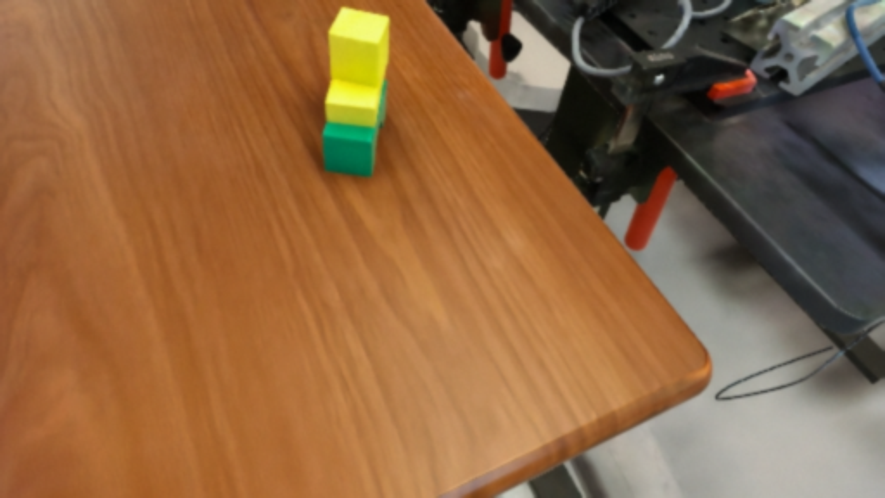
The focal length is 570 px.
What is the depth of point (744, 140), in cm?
37.5
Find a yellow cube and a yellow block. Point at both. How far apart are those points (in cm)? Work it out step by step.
Yellow cube: pixel (363, 54), depth ≈ 31.8 cm
Yellow block: pixel (341, 104), depth ≈ 32.3 cm
Offset in the image plane ≈ 3.0 cm
Depth offset = 32.3 - 31.8 = 0.5 cm
Total distance = sqrt(offset in the image plane^2 + depth offset^2) = sqrt(3.0^2 + 0.5^2) = 3.0 cm
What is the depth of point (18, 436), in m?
0.238
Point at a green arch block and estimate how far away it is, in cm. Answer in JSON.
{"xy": [346, 144], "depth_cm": 33.1}
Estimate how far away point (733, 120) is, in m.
0.387
